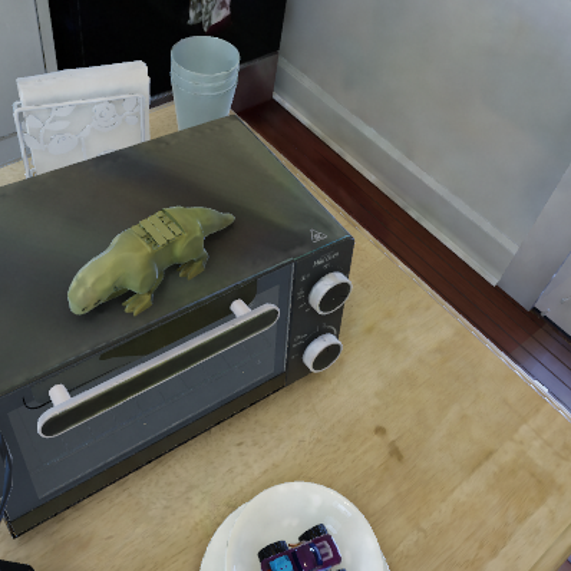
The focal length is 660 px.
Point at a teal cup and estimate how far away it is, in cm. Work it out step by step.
Pixel: (201, 59)
Endpoints: (172, 60), (239, 60)
Size in pixels = 239 - 172 = 67 px
True size: about 9.0 cm
Distance from the camera = focal length * true size / size in pixels = 660 * 9.0 / 67 = 88.7 cm
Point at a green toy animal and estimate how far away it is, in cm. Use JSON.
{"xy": [95, 281], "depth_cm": 48.9}
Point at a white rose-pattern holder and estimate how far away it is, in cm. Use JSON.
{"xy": [65, 144], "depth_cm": 81.2}
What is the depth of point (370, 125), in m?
2.274
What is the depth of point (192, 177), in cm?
64.1
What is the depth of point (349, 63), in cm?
223.8
